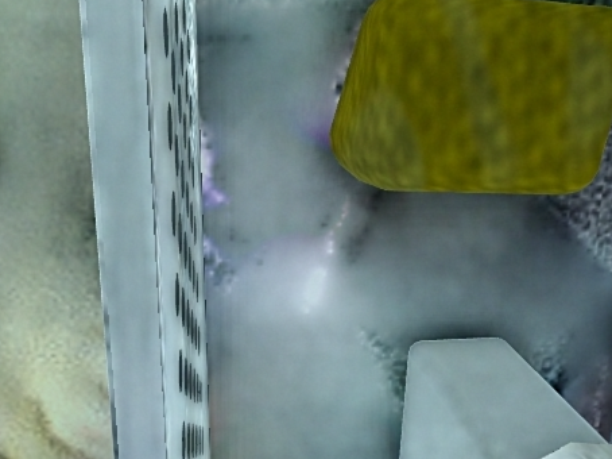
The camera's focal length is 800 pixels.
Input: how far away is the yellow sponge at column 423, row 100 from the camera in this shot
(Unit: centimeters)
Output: ~18.6 cm
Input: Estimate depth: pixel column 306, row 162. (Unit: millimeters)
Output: ~213 mm
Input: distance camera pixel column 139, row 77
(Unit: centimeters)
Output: ~8.8 cm
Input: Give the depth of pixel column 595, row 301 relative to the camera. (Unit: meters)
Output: ~0.244 m
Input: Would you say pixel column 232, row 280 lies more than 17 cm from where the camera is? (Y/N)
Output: Y
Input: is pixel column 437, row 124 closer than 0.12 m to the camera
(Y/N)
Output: N
